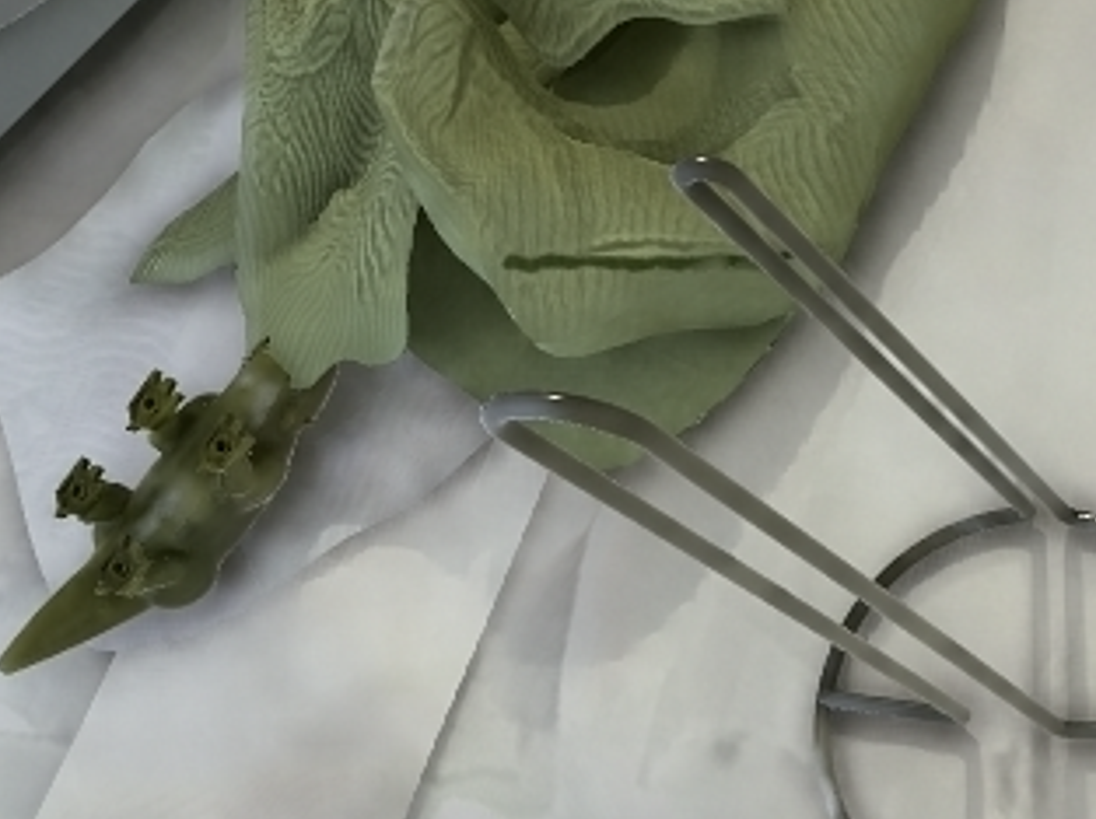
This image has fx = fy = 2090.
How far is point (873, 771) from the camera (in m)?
0.62
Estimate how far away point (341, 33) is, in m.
0.71
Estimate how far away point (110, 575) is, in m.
0.71
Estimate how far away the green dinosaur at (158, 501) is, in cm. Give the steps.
Real size ≈ 13.5 cm
Opposite edges: (53, 657), (269, 340)
Apparent size = sqrt((269 - 53)^2 + (657 - 340)^2) = 384 px
Distance = focal length * real size / apparent size = 2090 * 13.5 / 384 = 73.5 cm
